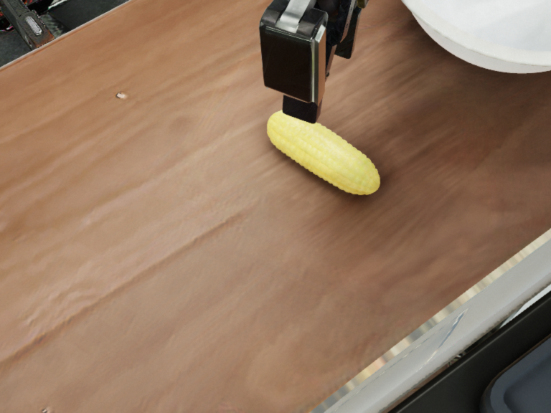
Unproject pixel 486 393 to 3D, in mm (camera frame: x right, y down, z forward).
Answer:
(149, 132, 571)

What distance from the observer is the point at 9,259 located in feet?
1.737

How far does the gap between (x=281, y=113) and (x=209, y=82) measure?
0.073 m

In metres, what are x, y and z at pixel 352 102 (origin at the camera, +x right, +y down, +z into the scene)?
(0.056, -0.076, 0.590)

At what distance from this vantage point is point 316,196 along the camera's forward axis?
555mm

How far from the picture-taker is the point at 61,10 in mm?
679

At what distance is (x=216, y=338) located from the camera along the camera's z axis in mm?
509

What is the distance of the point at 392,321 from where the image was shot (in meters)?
0.516

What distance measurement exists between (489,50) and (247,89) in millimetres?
174

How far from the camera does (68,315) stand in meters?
0.513

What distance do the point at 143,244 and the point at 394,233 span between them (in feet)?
0.551

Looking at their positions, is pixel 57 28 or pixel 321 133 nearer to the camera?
pixel 321 133

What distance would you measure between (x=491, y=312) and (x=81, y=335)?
24.9cm

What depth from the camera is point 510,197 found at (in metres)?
0.558

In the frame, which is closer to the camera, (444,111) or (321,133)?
(321,133)

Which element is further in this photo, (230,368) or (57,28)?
(57,28)

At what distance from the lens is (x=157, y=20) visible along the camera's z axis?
0.619 m
